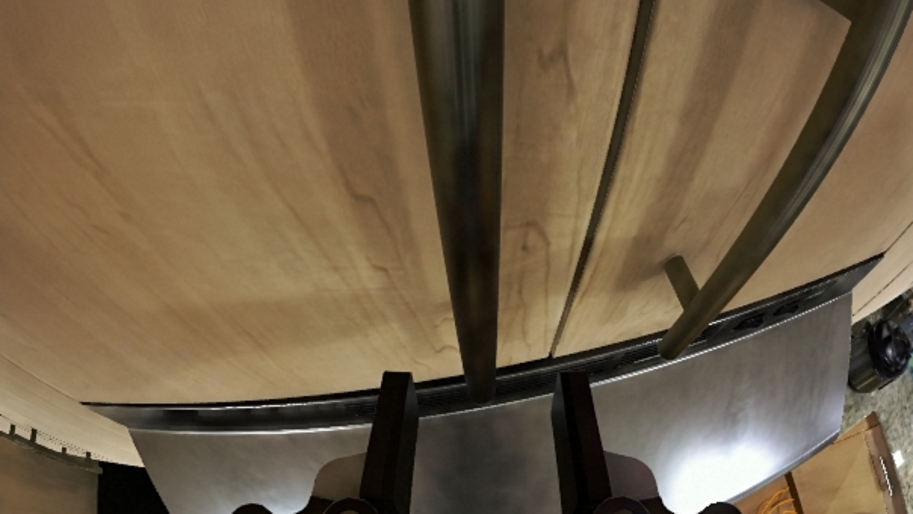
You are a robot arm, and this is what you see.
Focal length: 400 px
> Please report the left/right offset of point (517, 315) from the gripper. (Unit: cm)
right: 1.5cm
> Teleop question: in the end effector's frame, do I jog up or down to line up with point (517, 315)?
down
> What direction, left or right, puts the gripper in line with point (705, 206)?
right
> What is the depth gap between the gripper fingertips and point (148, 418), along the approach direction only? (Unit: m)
about 0.044m
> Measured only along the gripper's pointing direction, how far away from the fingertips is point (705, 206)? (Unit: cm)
about 5.4cm
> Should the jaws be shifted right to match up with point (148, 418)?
no
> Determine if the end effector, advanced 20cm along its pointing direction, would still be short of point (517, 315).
no
